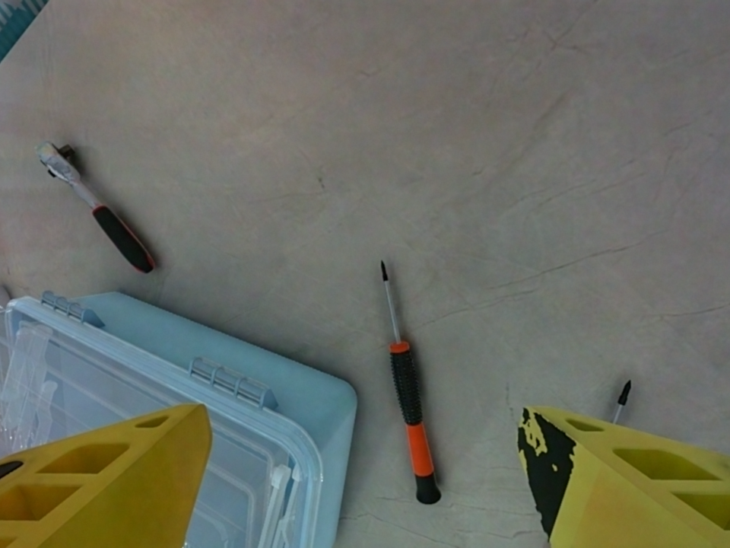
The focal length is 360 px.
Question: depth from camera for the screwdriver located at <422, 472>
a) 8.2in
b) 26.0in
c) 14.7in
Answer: a

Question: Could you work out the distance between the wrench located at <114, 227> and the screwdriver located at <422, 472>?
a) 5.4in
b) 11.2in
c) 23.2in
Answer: b

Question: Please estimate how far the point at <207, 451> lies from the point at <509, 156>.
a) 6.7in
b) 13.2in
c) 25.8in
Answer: a

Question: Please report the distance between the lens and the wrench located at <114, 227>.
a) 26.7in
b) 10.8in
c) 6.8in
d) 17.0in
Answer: b

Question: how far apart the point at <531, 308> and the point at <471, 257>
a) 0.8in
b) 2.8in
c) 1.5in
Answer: c

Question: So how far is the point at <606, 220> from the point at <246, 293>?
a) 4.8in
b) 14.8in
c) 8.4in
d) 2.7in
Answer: c

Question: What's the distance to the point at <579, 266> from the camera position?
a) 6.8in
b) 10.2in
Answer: a

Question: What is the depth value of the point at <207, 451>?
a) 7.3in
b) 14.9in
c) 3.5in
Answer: c

